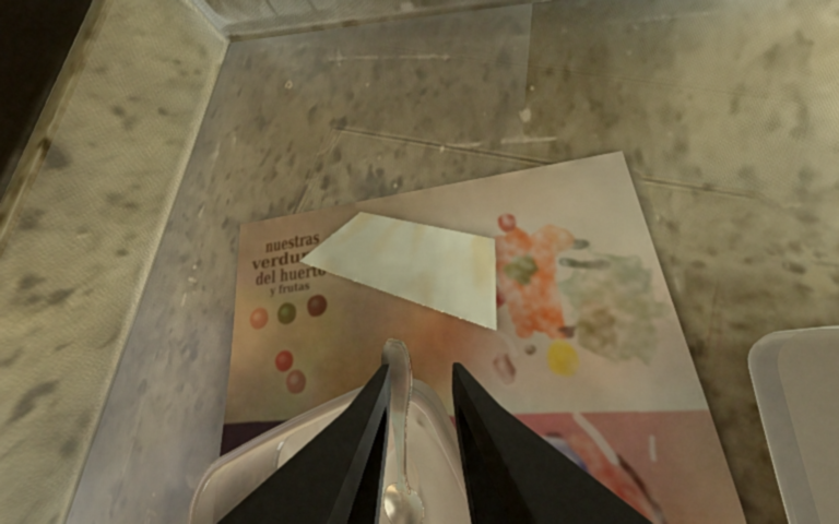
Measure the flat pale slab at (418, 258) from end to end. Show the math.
Real span ~ 12.0 cm
Edge pixels: (338, 230), (495, 285)
Apparent span = sqrt((495 - 338)**2 + (285 - 230)**2) = 166 px
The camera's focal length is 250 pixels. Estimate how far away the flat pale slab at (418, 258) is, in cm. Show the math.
Distance from the camera = focal length * real span / apparent span = 250 * 12.0 / 166 = 18.1 cm
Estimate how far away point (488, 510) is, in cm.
7.1
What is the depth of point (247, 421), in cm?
17.6
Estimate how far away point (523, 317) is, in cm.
15.4
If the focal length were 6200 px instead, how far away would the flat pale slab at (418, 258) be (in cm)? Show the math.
Distance from the camera = focal length * real span / apparent span = 6200 * 12.0 / 166 = 448.2 cm
